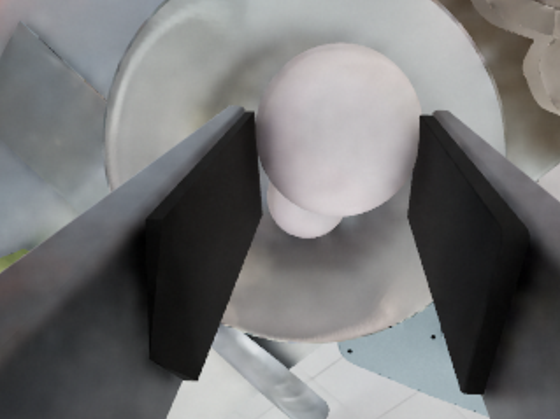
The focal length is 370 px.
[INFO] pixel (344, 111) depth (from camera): 7.3 cm
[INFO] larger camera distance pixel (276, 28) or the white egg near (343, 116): pixel (276, 28)
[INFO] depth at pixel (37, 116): 25.0 cm
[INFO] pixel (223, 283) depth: 7.0 cm
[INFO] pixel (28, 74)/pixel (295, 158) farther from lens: pixel (28, 74)
